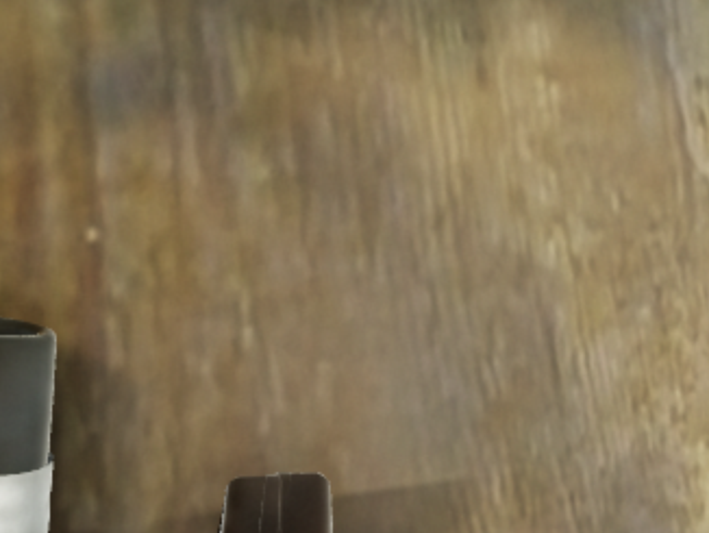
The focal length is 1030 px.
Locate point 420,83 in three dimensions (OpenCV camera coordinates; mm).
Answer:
(11, -30, 169)

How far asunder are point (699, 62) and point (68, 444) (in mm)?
136

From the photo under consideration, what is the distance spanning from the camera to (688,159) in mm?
194

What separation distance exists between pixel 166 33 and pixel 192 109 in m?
0.012

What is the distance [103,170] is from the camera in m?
0.143

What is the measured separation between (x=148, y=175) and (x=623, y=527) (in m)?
0.100

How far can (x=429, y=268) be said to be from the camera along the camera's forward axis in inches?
6.53

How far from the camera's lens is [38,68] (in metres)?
0.141

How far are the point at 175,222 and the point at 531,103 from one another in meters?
0.068

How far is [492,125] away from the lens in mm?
174

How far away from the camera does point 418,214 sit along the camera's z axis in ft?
0.545

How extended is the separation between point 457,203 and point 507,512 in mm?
51

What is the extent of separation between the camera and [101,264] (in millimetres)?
142

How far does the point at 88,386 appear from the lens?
0.140m

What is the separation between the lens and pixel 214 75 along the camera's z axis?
0.500 ft

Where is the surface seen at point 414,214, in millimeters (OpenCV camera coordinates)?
(10, -8, 166)

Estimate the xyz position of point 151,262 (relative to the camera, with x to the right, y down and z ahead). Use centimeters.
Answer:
(-2.9, -0.1, 14.5)

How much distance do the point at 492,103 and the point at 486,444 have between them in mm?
57
